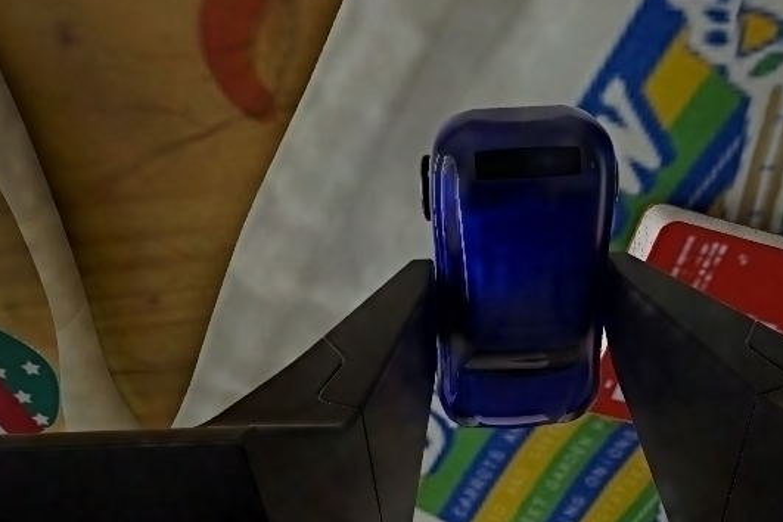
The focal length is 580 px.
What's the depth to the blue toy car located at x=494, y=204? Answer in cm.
8.6
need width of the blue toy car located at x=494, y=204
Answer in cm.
2.9
